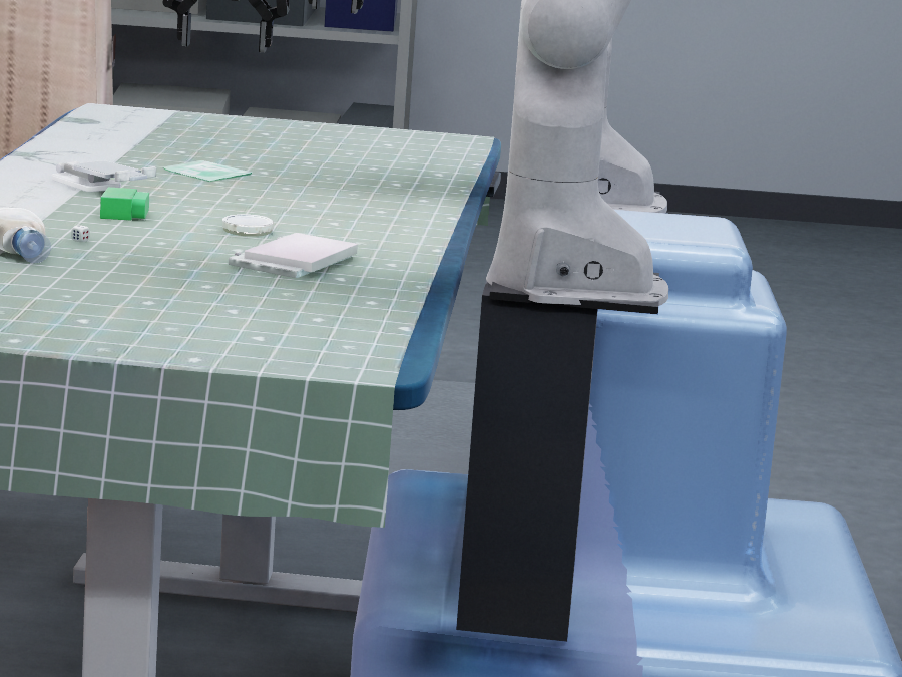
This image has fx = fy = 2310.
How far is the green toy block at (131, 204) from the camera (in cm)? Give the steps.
Actual size ~ 6.6 cm
Edges: (100, 204), (149, 204)
Size in pixels = 149 - 100 = 49 px
Depth = focal length * actual size / size in pixels = 2310 * 6.6 / 49 = 311.1 cm
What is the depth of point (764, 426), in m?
3.005
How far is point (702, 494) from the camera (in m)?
3.030
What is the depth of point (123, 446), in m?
2.443
